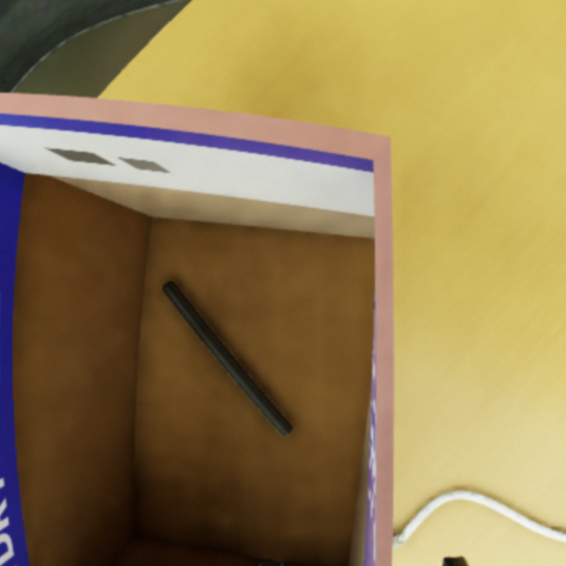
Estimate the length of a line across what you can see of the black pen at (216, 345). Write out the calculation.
Physical size: about 12.2 cm
Opposite edges: (165, 283), (288, 433)
Apparent size = sqrt((288 - 165)^2 + (433 - 283)^2) = 194 px
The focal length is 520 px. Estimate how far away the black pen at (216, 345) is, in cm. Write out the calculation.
Distance = focal length * physical size / apparent size = 520 * 12.2 / 194 = 32.7 cm
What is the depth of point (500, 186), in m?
0.333
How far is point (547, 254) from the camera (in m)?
0.333
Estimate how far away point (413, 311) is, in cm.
33.1
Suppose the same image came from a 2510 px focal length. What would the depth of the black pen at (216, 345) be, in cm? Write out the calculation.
Distance = focal length * physical size / apparent size = 2510 * 12.2 / 194 = 157.8 cm
